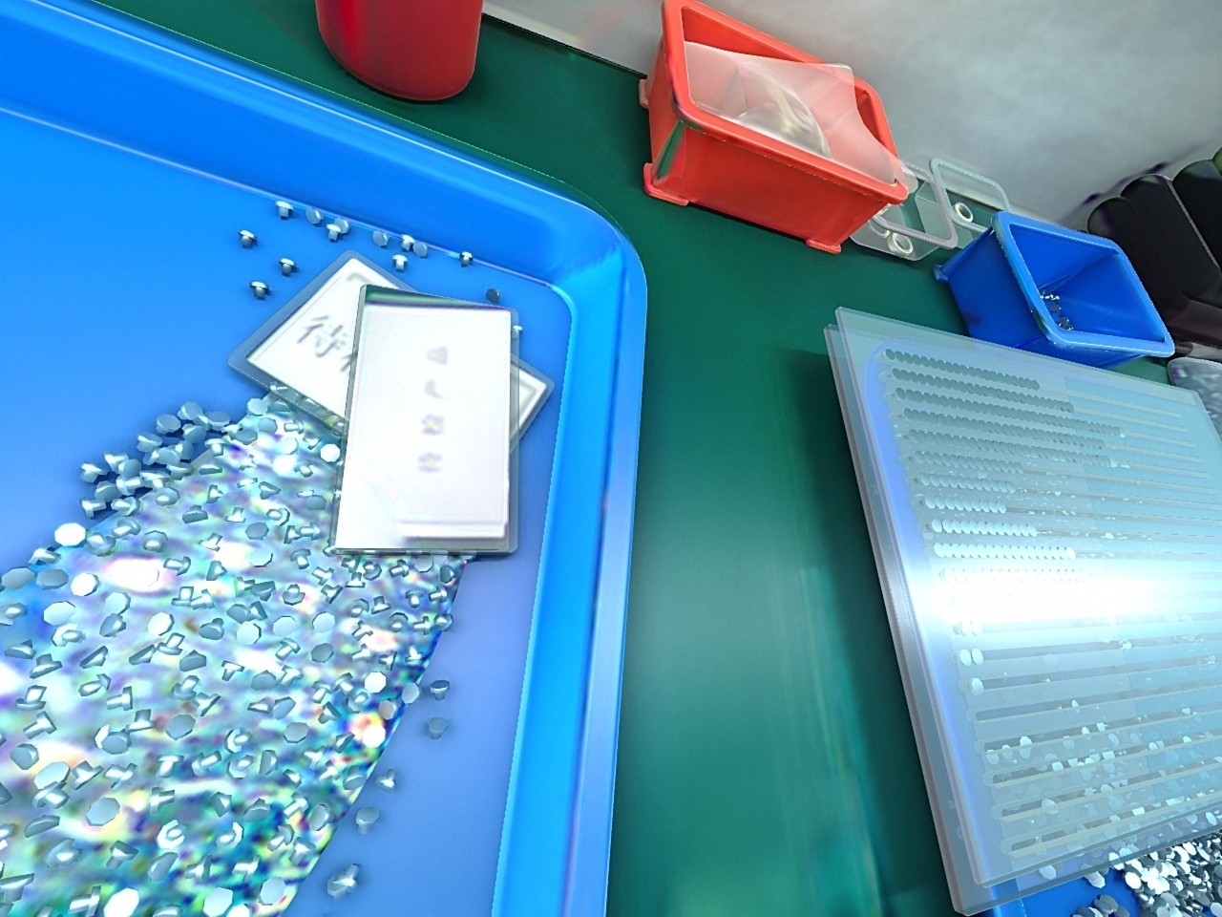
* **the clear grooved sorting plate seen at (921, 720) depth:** 19 cm
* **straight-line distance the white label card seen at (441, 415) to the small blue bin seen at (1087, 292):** 48 cm
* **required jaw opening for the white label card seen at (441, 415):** 6 cm
